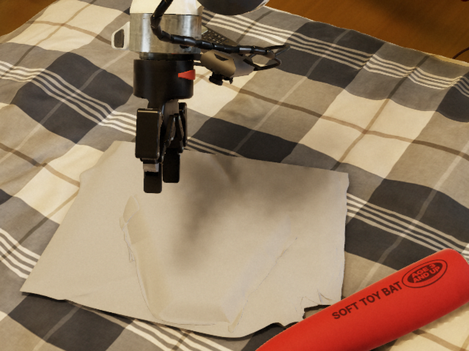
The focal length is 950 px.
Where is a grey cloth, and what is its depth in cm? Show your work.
Pixel: (277, 221)
Endpoints: (60, 223), (344, 263)
Apparent size = √((344 - 60)² + (263 - 223)²) = 287 px
Physical size ≈ 41.3 cm
Depth = focal length × physical size / apparent size = 950 × 41.3 / 287 = 136.7 cm
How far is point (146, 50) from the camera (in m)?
1.133
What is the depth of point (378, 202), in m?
1.337
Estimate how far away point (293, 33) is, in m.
1.661
